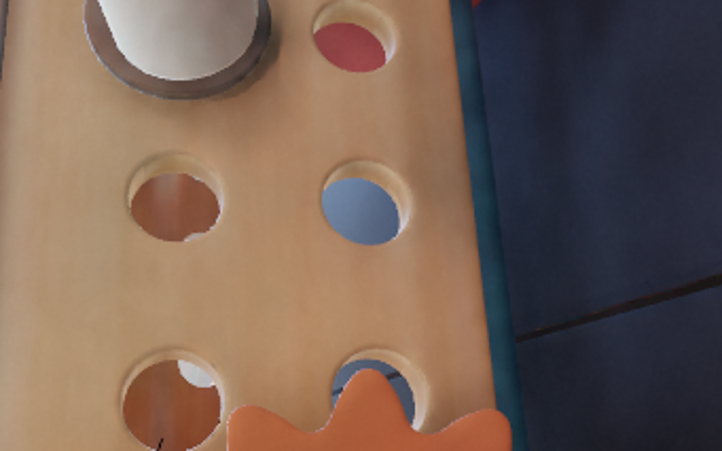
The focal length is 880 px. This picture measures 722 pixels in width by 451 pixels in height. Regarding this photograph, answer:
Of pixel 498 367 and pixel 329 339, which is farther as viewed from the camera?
pixel 498 367

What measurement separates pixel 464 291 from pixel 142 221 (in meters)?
0.151

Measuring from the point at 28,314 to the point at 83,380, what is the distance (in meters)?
0.014

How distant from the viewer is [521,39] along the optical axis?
269 mm

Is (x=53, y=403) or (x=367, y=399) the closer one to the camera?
(x=367, y=399)

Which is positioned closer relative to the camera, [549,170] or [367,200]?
[549,170]

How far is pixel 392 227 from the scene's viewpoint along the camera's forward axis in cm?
34.7

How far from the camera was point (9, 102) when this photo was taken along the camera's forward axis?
0.149m

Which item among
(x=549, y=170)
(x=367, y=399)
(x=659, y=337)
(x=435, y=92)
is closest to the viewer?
(x=367, y=399)

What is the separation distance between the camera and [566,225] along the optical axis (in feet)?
0.788

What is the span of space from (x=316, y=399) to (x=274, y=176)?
1.57 inches

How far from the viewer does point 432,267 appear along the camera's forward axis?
156 millimetres

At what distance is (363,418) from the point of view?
10.7 cm

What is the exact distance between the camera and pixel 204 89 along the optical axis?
0.507 feet

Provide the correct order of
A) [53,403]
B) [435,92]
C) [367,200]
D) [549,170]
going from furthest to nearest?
[367,200]
[549,170]
[435,92]
[53,403]

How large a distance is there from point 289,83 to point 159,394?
0.135 meters

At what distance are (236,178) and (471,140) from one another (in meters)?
0.113

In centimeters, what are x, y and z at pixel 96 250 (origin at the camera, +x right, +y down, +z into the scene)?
(-4.4, 0.4, 14.4)

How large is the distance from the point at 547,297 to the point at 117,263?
13.8 cm

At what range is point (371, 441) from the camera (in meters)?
0.105

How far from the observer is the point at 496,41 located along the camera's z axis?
283mm

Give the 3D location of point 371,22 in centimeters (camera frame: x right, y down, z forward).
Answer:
(0.2, -4.1, 17.8)

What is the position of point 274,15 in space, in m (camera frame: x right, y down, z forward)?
(-0.017, -0.040, 0.167)
